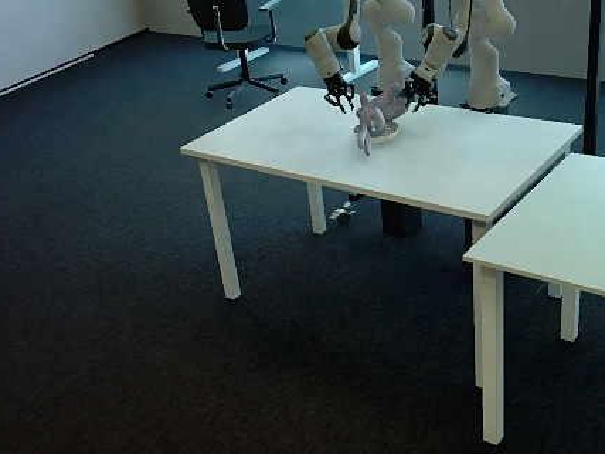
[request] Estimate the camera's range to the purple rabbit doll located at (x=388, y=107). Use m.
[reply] Approximately 3.16 m.
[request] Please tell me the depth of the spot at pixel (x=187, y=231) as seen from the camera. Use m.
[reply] Approximately 4.27 m.
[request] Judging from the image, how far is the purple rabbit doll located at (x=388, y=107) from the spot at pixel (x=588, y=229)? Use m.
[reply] Approximately 1.08 m.
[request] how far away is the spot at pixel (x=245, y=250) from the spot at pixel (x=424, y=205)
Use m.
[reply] Approximately 1.56 m.
